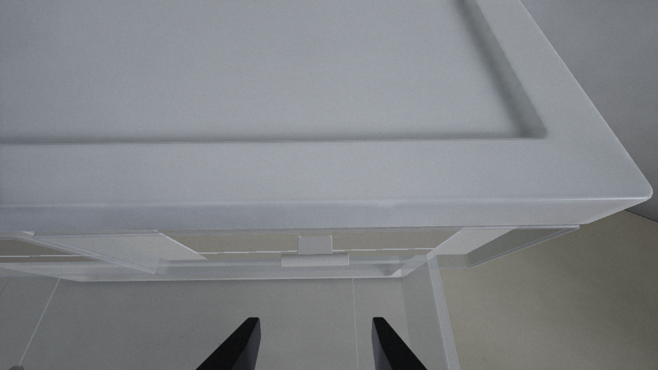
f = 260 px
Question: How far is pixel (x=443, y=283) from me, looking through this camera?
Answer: The camera is separated from pixel (x=443, y=283) by 27.5 cm.

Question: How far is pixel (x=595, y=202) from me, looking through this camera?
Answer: The camera is separated from pixel (x=595, y=202) by 6.3 cm.

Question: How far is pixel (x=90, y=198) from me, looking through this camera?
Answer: The camera is separated from pixel (x=90, y=198) by 6.3 cm.

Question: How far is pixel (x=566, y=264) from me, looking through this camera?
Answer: The camera is separated from pixel (x=566, y=264) by 28.4 cm.

